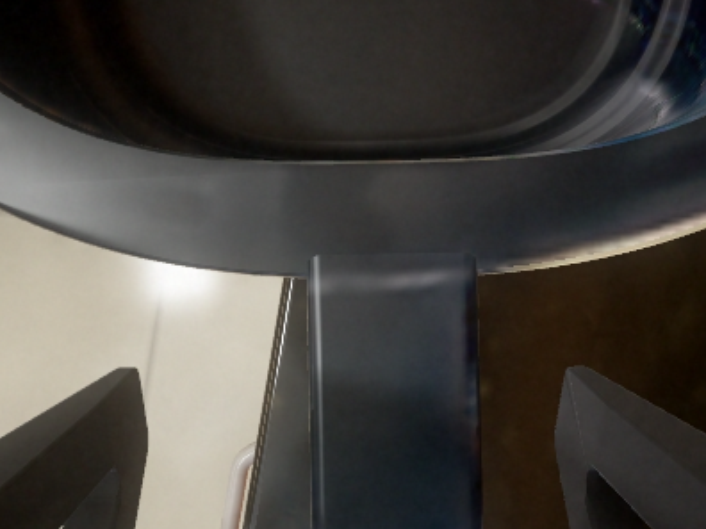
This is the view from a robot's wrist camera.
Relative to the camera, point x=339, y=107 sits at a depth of 8.7in.
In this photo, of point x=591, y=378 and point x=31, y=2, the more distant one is point x=31, y=2.
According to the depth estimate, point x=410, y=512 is 4.9in from the camera.
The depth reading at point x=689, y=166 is 5.0in.
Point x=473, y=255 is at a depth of 5.0in.
